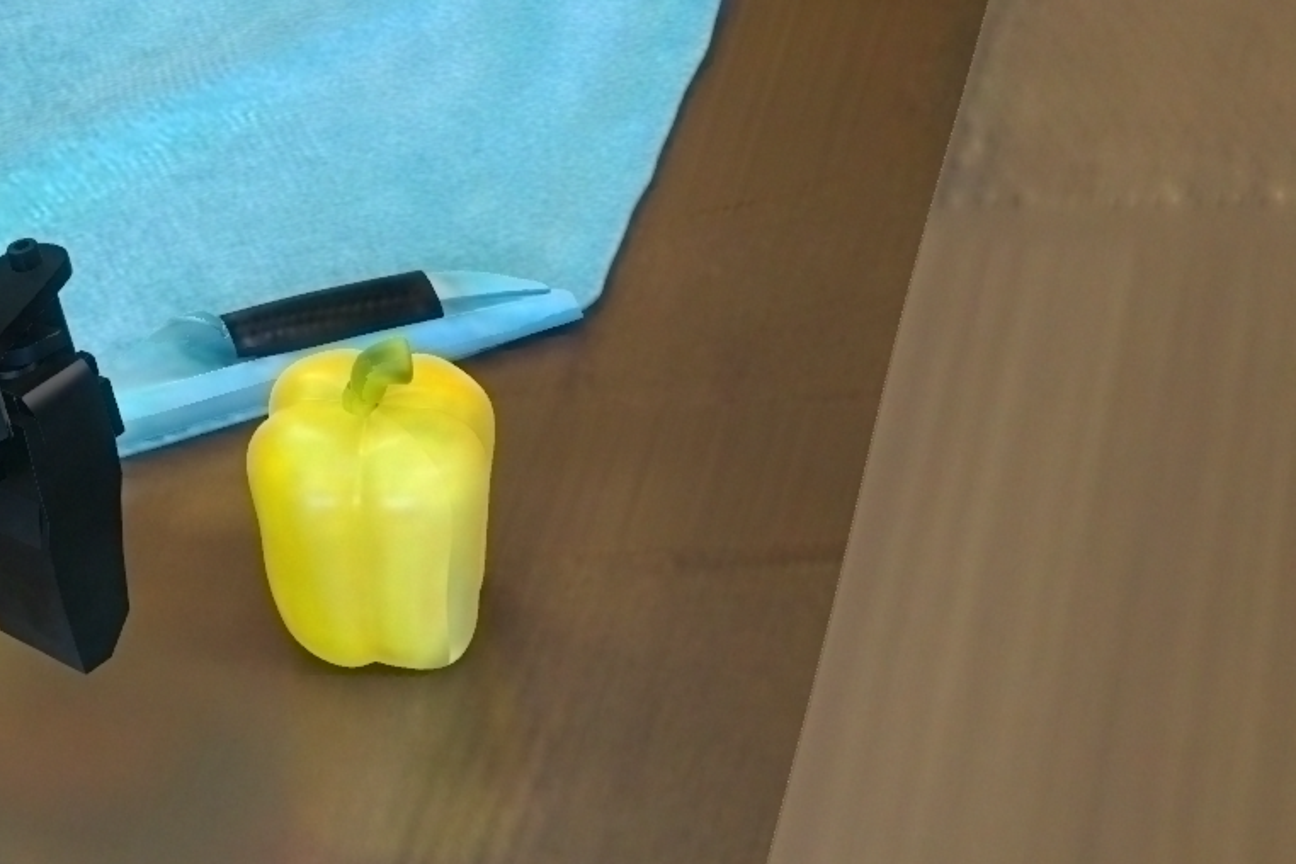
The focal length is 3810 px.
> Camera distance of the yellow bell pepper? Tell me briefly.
The depth is 70.8 cm.
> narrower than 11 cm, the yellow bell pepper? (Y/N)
Y.
